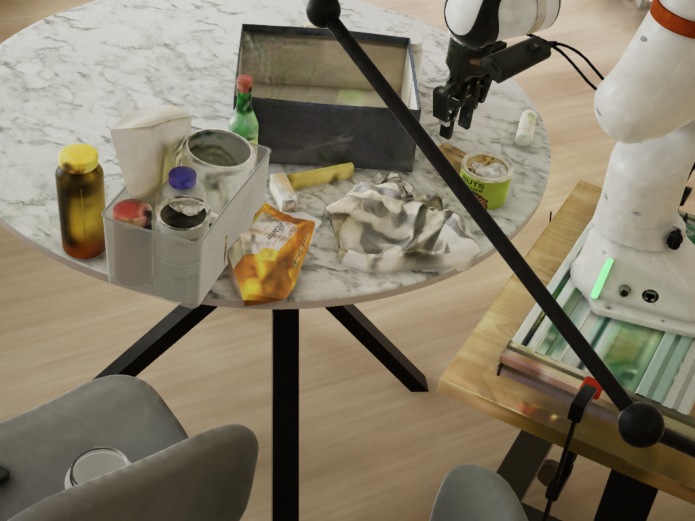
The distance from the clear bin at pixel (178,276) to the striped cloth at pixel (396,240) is 1 foot.
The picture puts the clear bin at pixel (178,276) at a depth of 5 feet.
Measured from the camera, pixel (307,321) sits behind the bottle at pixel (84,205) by 4 feet.
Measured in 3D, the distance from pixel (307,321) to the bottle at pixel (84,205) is 4 feet.
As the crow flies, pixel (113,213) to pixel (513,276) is 2 feet.
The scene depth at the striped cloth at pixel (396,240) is 6 feet.
